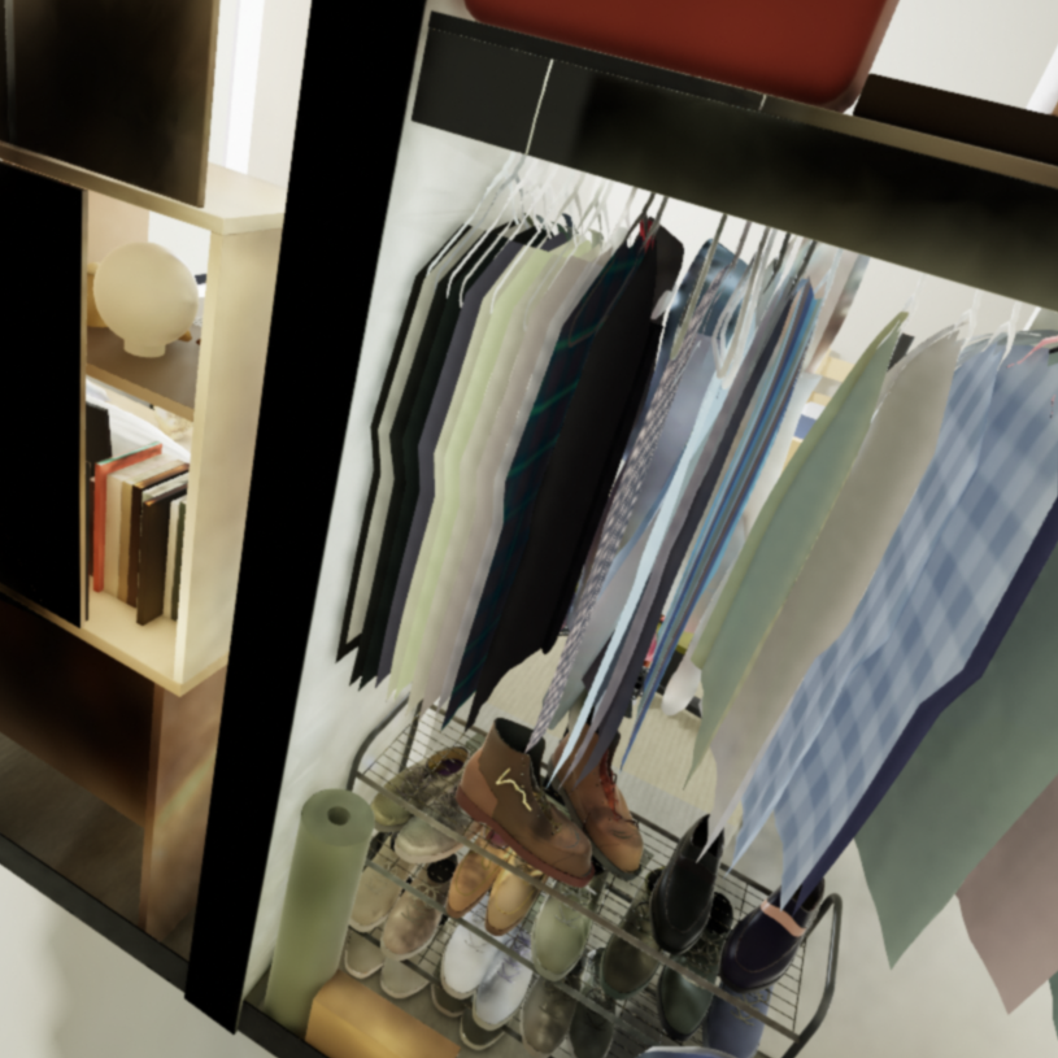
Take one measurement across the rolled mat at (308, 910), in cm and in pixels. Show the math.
Real span ≈ 12.2 cm
Opposite edges: (283, 904), (348, 921)
Span in pixels = √((348 - 283)² + (921 - 904)²) = 67 px
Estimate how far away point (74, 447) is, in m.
1.28
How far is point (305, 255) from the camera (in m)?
0.97
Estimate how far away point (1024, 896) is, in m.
1.03
